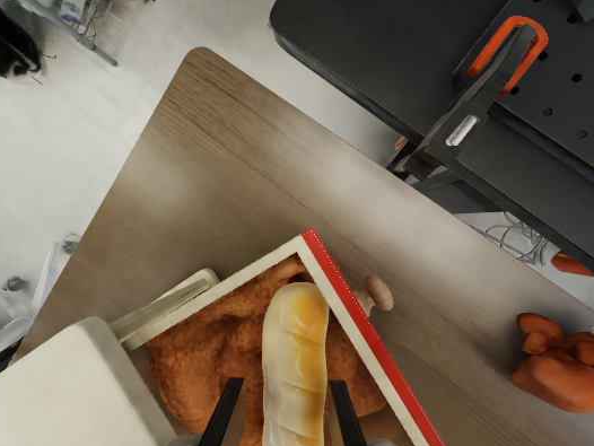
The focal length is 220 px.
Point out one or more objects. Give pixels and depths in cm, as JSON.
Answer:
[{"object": "open drawer", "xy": [421, 434], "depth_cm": 9.1}, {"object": "orange plush toy", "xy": [566, 364], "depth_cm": 13.3}, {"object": "yellow toy bread", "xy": [293, 445], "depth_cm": 9.1}]

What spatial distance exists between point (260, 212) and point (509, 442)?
0.895 ft

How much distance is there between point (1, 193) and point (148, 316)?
63.98 inches

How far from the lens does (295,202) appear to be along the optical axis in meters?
0.185

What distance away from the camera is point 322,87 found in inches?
35.15

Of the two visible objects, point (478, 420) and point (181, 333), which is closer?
point (181, 333)

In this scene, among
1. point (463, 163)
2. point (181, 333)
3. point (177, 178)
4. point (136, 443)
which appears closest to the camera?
point (136, 443)

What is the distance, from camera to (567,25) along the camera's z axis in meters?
0.145

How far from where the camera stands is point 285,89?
2.979 ft

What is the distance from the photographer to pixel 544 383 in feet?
0.422

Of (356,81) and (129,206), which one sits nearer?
(356,81)

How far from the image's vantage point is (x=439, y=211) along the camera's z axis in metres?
0.172

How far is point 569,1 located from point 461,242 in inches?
6.31

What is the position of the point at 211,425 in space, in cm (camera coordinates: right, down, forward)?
(-2.9, 6.9, 7.1)

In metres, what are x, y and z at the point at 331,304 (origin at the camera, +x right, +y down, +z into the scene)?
(0.015, 0.036, 0.095)

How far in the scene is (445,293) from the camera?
0.172 meters

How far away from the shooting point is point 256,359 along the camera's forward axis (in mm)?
121

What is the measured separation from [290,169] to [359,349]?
139mm
